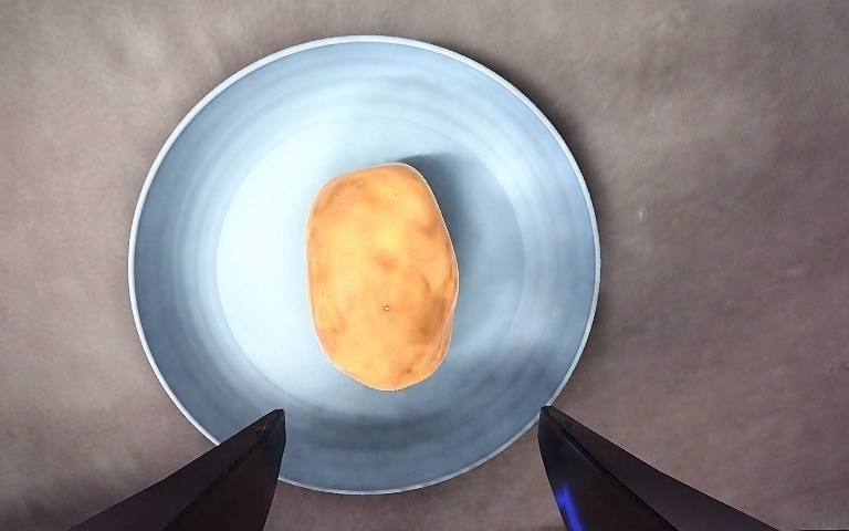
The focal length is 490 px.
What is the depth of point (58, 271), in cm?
21.5
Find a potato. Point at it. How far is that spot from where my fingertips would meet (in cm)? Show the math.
Where the fingertips would meet: pixel (414, 429), depth ~ 12.8 cm
Potato: pixel (386, 280), depth ~ 17.3 cm
Ahead = object depth - fingertip depth = 17.3 - 12.8 = 4.5 cm
Right of the fingertips ~ -1.1 cm
Down from the fingertips ~ -3.7 cm
Distance = sqrt(ahead**2 + right**2 + down**2) = sqrt(4.5**2 + (-1.1)**2 + (-3.7)**2) = 5.9 cm
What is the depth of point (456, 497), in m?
0.266
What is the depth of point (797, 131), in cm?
24.6
